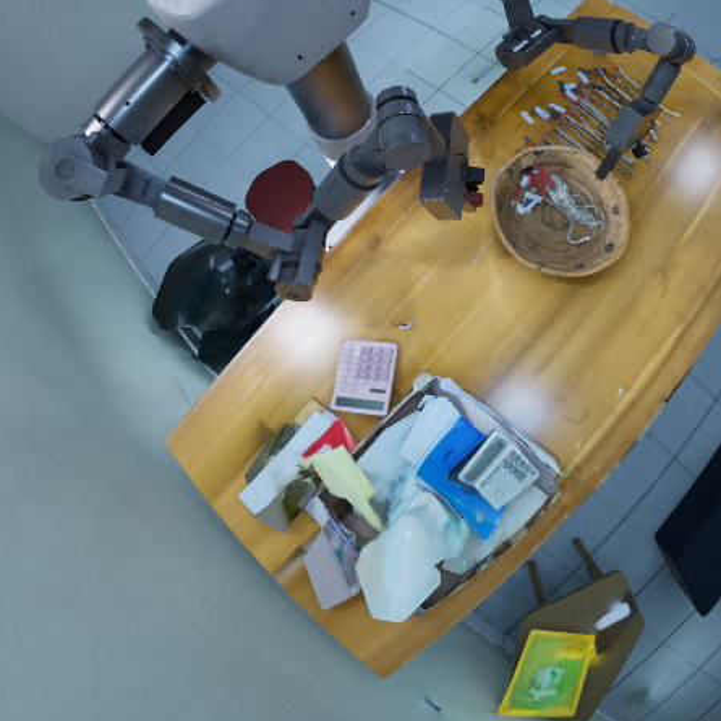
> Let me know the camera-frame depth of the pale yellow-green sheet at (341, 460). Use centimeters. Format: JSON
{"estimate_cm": 85.2}
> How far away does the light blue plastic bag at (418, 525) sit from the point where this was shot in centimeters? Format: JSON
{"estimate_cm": 75.9}
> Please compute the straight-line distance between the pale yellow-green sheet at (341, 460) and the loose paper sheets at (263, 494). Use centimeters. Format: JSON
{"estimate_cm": 23.3}
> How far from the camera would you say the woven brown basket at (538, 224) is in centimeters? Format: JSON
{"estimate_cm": 85.6}
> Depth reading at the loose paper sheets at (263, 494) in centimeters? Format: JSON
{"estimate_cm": 96.2}
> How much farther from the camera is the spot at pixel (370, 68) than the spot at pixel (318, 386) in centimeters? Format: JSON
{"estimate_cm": 86.6}
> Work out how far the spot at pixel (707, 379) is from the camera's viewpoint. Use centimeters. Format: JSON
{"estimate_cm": 138.3}
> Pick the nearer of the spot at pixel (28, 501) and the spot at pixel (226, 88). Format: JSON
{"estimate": "spot at pixel (28, 501)"}
